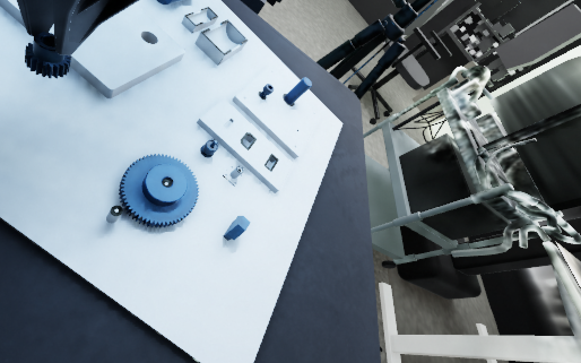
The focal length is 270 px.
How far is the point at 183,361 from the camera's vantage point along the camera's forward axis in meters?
0.20

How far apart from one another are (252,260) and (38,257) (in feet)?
0.51

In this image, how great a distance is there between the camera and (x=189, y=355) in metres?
0.20

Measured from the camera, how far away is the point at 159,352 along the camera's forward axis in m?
0.19

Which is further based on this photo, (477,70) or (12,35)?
(477,70)

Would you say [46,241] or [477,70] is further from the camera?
[477,70]

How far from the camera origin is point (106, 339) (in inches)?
6.92

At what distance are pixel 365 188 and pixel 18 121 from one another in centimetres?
41.7

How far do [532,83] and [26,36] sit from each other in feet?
5.17

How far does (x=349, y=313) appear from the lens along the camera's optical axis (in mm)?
321

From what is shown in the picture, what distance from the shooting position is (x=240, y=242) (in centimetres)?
25.5

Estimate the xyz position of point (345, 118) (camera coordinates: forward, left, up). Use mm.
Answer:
(500, -98, 123)

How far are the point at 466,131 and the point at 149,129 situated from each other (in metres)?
1.24

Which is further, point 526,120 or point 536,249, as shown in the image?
point 536,249

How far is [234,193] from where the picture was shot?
10.65 inches

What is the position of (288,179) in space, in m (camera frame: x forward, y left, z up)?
(0.329, 0.005, 0.006)

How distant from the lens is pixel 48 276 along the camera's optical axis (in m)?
0.17
